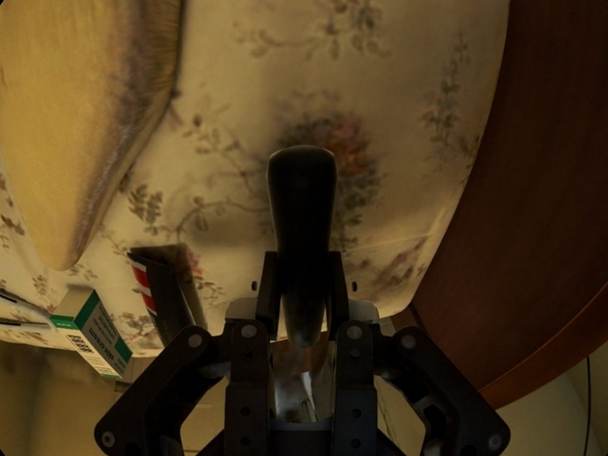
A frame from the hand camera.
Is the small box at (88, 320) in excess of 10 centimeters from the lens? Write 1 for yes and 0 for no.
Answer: 1
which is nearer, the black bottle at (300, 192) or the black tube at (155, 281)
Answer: That's the black bottle.
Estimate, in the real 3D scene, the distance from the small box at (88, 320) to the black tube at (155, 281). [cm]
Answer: It comes to 8.3 centimeters.
